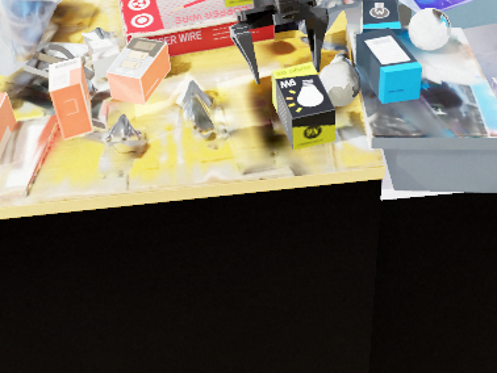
Question: Give me the longest visible dimension of the black green bulb box seen at (291, 99). Report lengths in mm. Answer in a sentence.
Answer: The span of the black green bulb box seen at (291, 99) along its longest direction is 116 millimeters.

